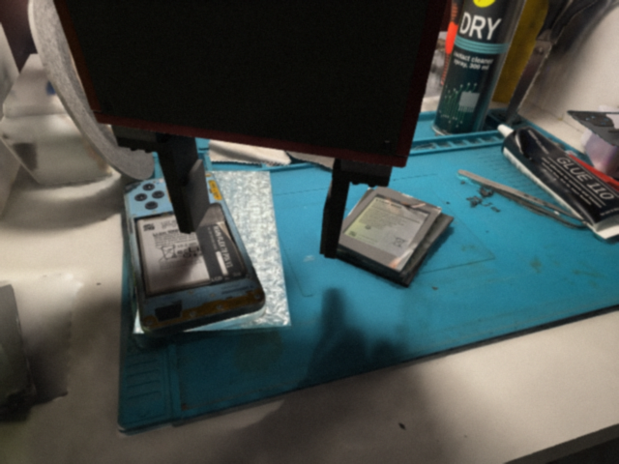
The spray can @ <482, 43> and the spot at pixel <556, 280>: which of them is farther from the lens? the spray can @ <482, 43>
What's the camera's distance to the spot at pixel <285, 231>? Measure in cm. 33.0 cm
Report the depth value at the black glue tube @ <604, 200>. Measure in cm. 35.8 cm
Depth to the phone battery @ <382, 243>, please. Measure in cm. 30.5 cm
For this photo, is the spot at pixel <560, 210> or the spot at pixel <270, 390> closer to the camera? the spot at pixel <270, 390>
The spot at pixel <486, 212> is how far from the camera? Measure in cm. 36.6 cm
Depth of the spot at pixel <203, 22> from the viewer? Measure in cm. 16.2 cm
